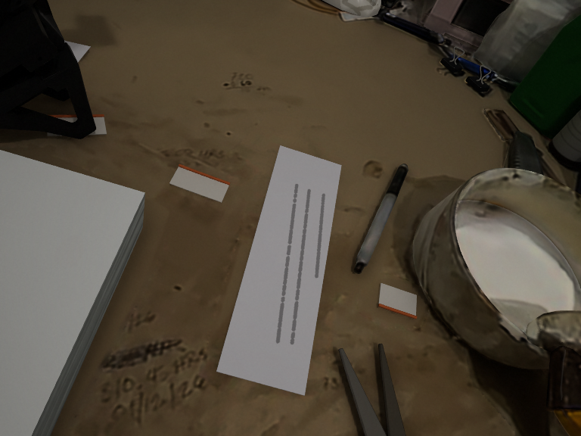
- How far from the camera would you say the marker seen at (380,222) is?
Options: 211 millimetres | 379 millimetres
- 379 millimetres
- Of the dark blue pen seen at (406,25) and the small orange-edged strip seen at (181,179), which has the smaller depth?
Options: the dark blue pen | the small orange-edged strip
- the small orange-edged strip
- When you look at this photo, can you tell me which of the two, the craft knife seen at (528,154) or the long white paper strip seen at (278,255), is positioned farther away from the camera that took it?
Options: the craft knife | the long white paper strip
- the craft knife
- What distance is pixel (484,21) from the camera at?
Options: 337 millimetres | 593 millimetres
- 593 millimetres
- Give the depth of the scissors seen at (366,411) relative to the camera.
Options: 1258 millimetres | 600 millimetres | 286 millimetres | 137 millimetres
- 286 millimetres
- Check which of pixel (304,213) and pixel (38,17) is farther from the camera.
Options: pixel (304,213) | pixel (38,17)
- pixel (304,213)
